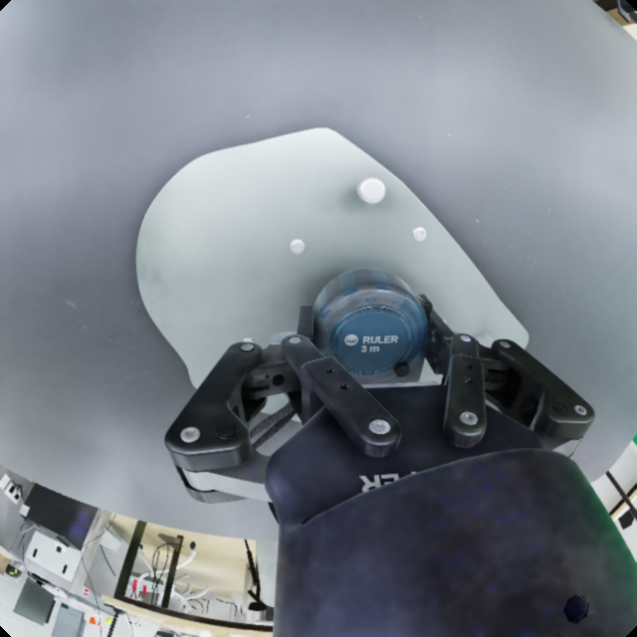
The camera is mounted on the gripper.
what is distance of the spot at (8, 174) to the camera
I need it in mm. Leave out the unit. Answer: 136
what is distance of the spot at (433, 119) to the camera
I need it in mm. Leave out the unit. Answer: 150
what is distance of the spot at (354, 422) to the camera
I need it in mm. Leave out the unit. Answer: 74
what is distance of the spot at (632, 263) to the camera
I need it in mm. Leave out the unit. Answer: 192
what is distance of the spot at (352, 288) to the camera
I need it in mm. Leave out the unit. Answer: 137
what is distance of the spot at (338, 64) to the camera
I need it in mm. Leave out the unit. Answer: 135
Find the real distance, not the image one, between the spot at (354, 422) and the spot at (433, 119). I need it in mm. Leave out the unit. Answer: 177
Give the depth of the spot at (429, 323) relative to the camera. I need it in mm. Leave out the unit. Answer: 149
